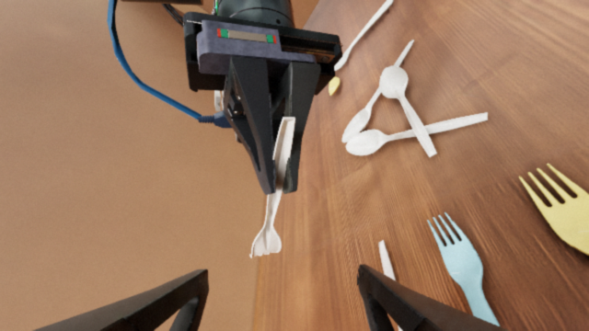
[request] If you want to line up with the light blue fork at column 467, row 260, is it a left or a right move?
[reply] right
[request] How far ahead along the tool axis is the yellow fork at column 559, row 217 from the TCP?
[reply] 25mm
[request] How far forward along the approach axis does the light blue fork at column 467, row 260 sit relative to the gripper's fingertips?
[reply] 51mm
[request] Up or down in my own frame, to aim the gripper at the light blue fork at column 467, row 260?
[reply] down
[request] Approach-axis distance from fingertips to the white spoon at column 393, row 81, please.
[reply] 224mm
